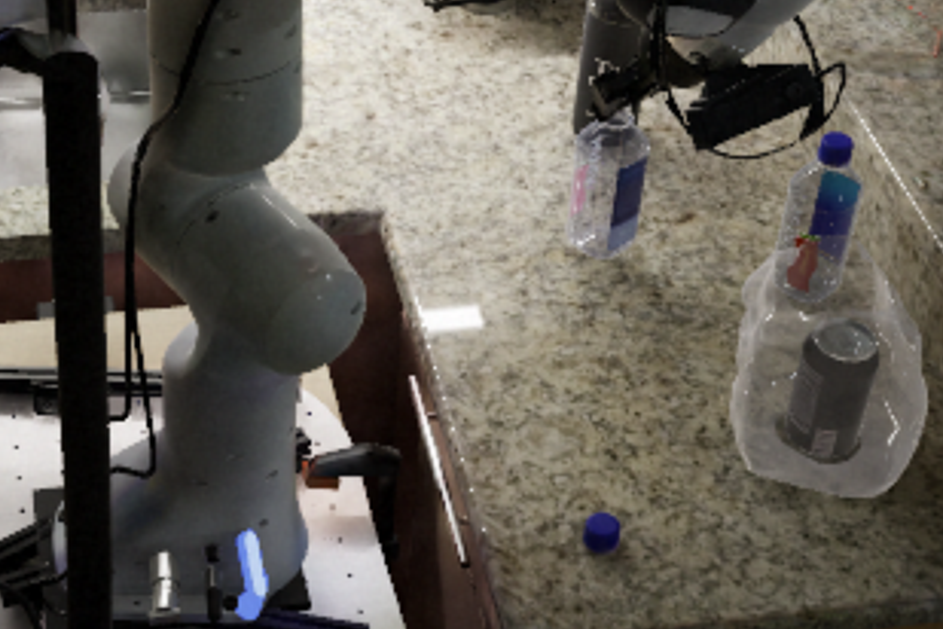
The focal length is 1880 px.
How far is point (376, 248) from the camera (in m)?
2.056
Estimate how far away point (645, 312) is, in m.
1.859
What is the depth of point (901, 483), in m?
1.680
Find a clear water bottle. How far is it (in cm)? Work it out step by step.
Pixel: (611, 215)
Opposite edges: (570, 175), (643, 186)
Size in pixels = √((643 − 570)² + (186 − 175)²) = 74 px
Real size ≈ 7.1 cm
Depth = focal length × real size / size in pixels = 1880 × 7.1 / 74 = 180.4 cm
